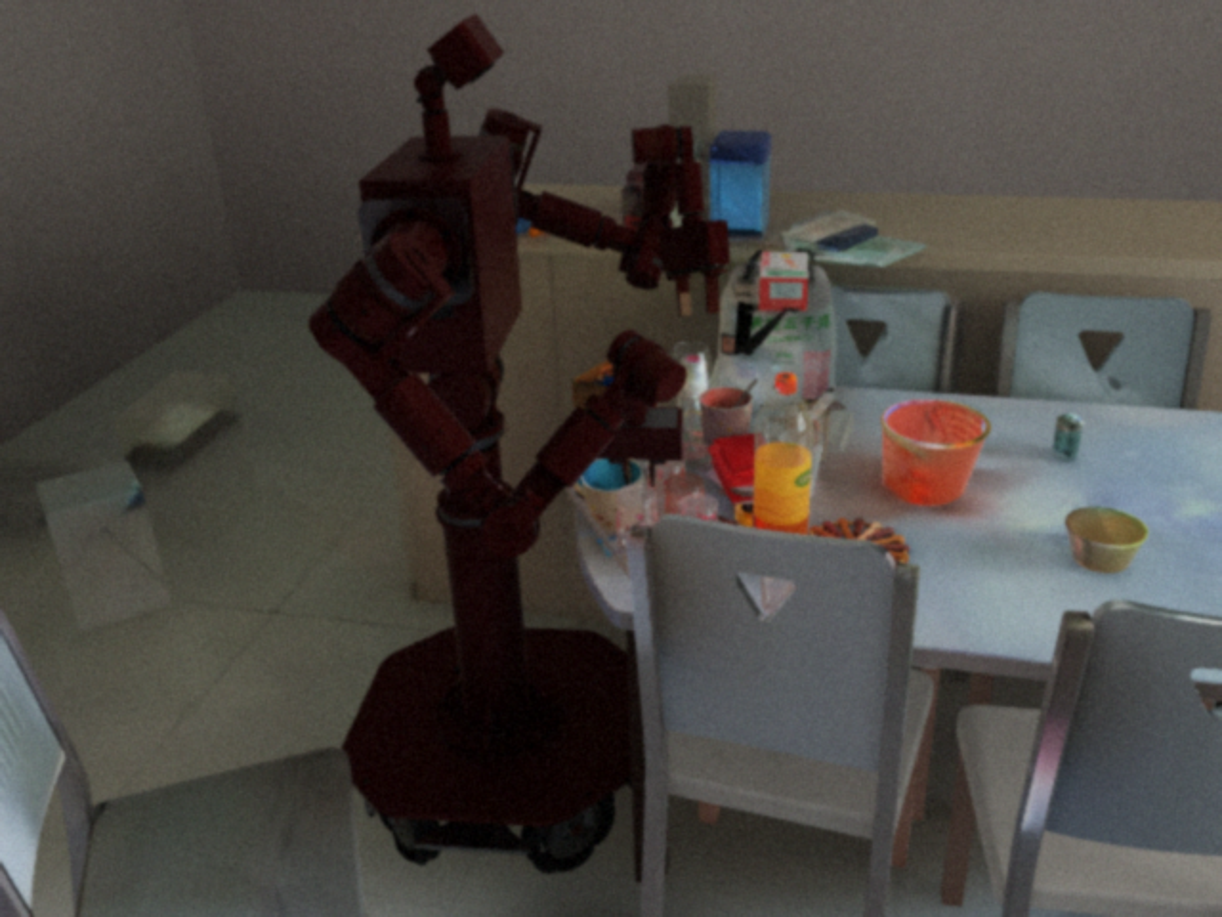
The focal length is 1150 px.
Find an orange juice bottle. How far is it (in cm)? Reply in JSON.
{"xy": [791, 474], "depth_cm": 170.6}
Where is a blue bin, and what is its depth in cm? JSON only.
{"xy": [737, 151], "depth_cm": 231.5}
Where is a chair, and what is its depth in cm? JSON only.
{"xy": [839, 707], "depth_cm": 158.9}
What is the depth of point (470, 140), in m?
1.859
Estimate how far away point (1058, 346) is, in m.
2.236
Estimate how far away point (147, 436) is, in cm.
316.7
